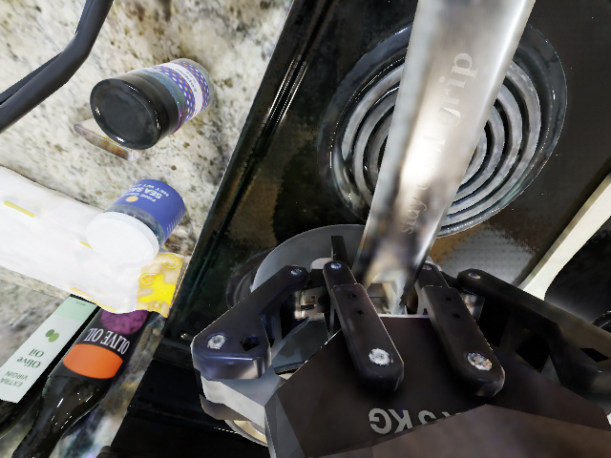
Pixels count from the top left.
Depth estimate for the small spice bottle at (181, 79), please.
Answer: 203 millimeters
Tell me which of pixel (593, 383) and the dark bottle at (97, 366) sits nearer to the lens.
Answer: Pixel (593, 383)
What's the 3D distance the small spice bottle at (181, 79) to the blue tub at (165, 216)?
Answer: 148 millimeters
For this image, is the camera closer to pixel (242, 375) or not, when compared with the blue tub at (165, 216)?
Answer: Yes
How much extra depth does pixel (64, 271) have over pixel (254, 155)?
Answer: 106 millimeters
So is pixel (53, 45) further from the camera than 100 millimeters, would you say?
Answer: Yes
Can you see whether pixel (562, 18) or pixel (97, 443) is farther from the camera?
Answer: Pixel (97, 443)
